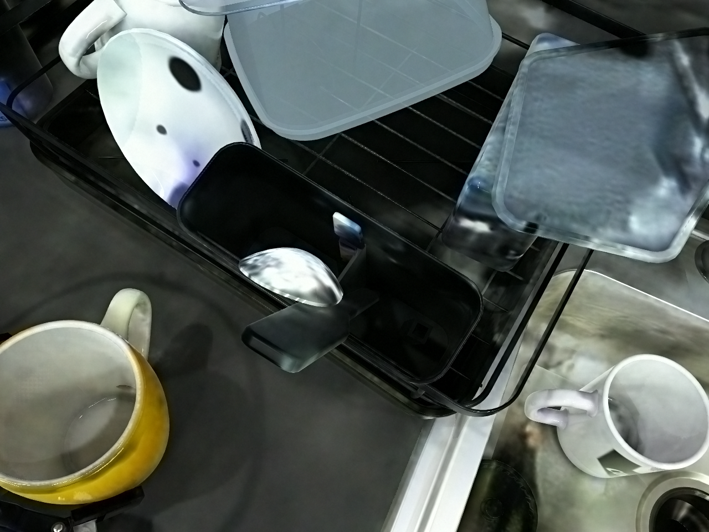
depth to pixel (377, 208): 0.450 metres
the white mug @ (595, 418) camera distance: 0.445 metres
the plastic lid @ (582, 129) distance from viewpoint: 0.343 metres
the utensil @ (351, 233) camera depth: 0.267 metres
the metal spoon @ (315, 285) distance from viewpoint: 0.201 metres
